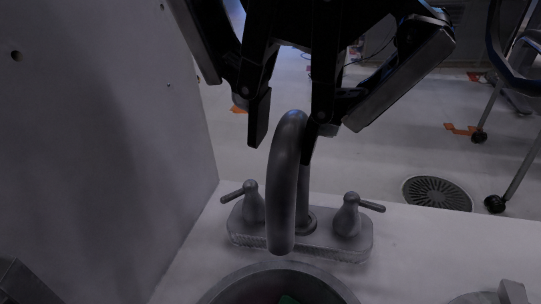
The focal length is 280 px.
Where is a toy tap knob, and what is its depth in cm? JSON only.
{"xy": [346, 220], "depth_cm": 27.6}
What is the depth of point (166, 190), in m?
0.266
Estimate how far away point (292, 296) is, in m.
0.294
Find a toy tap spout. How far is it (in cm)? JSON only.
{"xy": [290, 186], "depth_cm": 16.6}
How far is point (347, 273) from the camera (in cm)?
27.9
